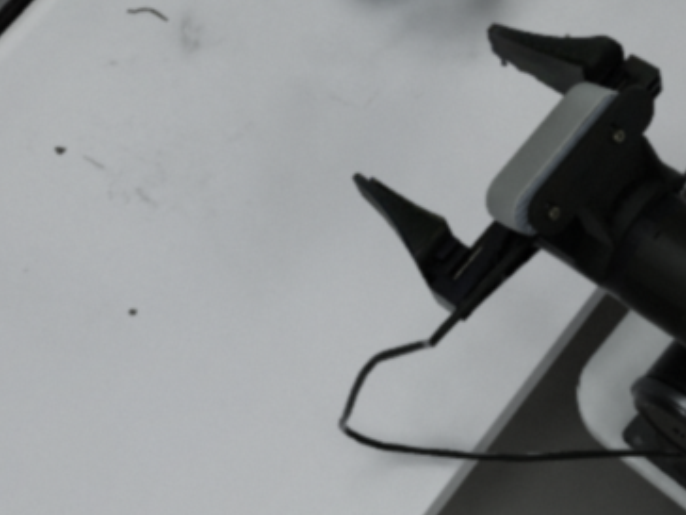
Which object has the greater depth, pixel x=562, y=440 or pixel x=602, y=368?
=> pixel x=562, y=440
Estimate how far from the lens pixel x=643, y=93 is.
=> 58.4 centimeters
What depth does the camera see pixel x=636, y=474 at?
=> 153.5 centimeters
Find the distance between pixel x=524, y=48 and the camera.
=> 69.4 centimeters
